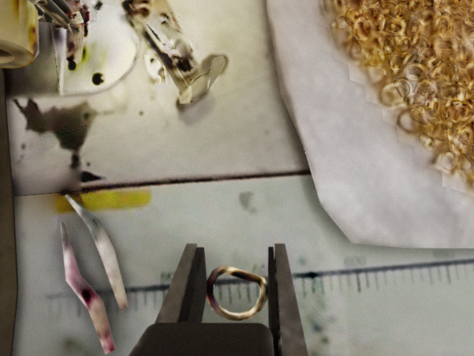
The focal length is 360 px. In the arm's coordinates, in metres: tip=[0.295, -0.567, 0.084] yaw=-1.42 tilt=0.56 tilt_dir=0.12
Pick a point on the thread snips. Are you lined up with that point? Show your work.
Thread snips: pixel (74, 278)
Going straight down, the gripper lands at: (240, 252)
Gap right in the image ≈ -0.086 m
Gap up in the image ≈ -0.011 m
Image right, in the arm's axes = (cos(yaw), sin(yaw)) = (cos(-1.42), sin(-1.42)) = (0.150, -0.989)
Image up, in the arm's axes = (-sin(yaw), cos(yaw)) = (0.989, 0.150)
Move = gap right × image right + gap up × image up = -0.086 × (0.150, -0.989) + (-0.011) × (0.989, 0.150) = (-0.024, 0.083) m
Goal = tip + move = (0.295, -0.567) + (-0.024, 0.083) = (0.271, -0.484) m
Length of the move = √((-0.024)² + 0.083²) = 0.086 m
Lined up (within 0.02 m)? 0.086 ≥ 0.02, so no
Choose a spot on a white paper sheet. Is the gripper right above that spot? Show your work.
White paper sheet: pixel (406, 210)
Going straight down, the gripper lands at: (240, 252)
Gap right in the image ≈ 0.088 m
Gap up in the image ≈ 0.023 m
Image right, in the arm's axes = (cos(yaw), sin(yaw)) = (cos(-1.42), sin(-1.42)) = (0.150, -0.989)
Image up, in the arm's axes = (-sin(yaw), cos(yaw)) = (0.989, 0.150)
Move = gap right × image right + gap up × image up = 0.088 × (0.150, -0.989) + 0.023 × (0.989, 0.150) = (0.036, -0.084) m
Goal = tip + move = (0.295, -0.567) + (0.036, -0.084) = (0.331, -0.651) m
Length of the move = √(0.036² + (-0.084)²) = 0.091 m
Lined up (within 0.02 m)? 0.091 ≥ 0.02, so no
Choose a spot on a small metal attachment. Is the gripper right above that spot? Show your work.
Small metal attachment: pixel (157, 62)
Going straight down, the gripper lands at: (240, 252)
Gap right in the image ≈ -0.048 m
Gap up in the image ≈ 0.108 m
Image right, in the arm's axes = (cos(yaw), sin(yaw)) = (cos(-1.42), sin(-1.42)) = (0.150, -0.989)
Image up, in the arm's axes = (-sin(yaw), cos(yaw)) = (0.989, 0.150)
Move = gap right × image right + gap up × image up = -0.048 × (0.150, -0.989) + 0.108 × (0.989, 0.150) = (0.100, 0.064) m
Goal = tip + move = (0.295, -0.567) + (0.100, 0.064) = (0.395, -0.503) m
Length of the move = √(0.100² + 0.064²) = 0.119 m
Lined up (within 0.02 m)? 0.119 ≥ 0.02, so no
